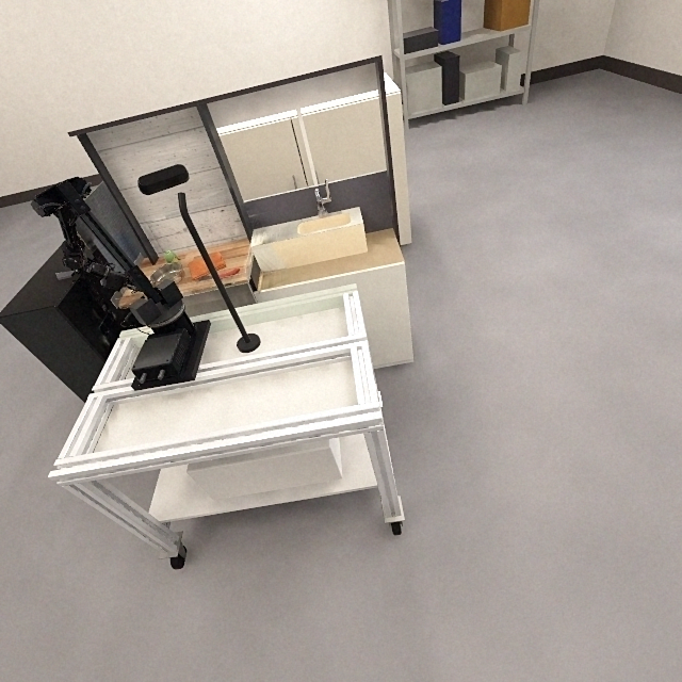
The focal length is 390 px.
Question: What depth would a depth sensor at the camera report for pixel (472, 586)? Reply in plain English.
Answer: Somewhere near 90.2 cm.

Question: What depth would a depth sensor at the camera report for pixel (55, 581)? Reply in plain English.
Answer: Somewhere near 109.6 cm.

Question: What depth would a depth sensor at the camera report for pixel (423, 187)? Reply in plain English.
Answer: Somewhere near 243.5 cm.

Question: What depth would a depth sensor at the camera report for pixel (10, 353)? Reply in plain English.
Answer: Somewhere near 197.8 cm.

Question: What depth would a depth sensor at the camera report for pixel (665, 474)? Reply in plain English.
Answer: Somewhere near 99.3 cm.

Question: What depth would a depth sensor at the camera report for pixel (196, 275)? Reply in plain English.
Answer: Somewhere near 112.7 cm.

